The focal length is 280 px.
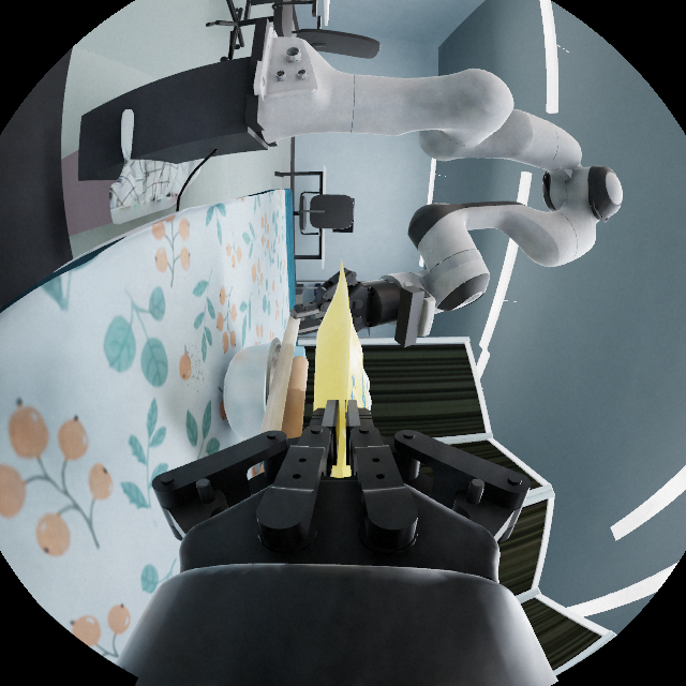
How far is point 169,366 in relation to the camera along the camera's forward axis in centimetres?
17.8

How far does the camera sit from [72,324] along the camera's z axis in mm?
83

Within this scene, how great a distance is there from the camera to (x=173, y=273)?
0.584 ft

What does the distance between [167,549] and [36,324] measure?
6.79 inches

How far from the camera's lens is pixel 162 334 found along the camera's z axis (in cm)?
16.8

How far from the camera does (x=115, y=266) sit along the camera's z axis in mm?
112

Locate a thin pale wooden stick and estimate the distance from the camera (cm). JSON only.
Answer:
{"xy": [279, 402], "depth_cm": 23.9}

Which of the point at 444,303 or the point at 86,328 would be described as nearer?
the point at 86,328

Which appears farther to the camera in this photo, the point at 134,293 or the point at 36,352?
the point at 134,293

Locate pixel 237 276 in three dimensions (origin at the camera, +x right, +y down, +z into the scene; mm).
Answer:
(-137, -87, 334)

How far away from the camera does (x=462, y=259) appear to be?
38.6cm

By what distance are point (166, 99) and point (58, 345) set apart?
0.45 meters

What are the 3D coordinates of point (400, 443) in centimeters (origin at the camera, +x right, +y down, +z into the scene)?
(2.3, 4.0, 10.3)

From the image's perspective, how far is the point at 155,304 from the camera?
158 millimetres

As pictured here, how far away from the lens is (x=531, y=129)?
0.991 feet

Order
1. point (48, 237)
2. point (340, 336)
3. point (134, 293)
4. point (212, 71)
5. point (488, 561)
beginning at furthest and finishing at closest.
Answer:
point (48, 237)
point (212, 71)
point (340, 336)
point (134, 293)
point (488, 561)

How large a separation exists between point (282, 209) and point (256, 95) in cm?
36.7

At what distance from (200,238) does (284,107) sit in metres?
0.26
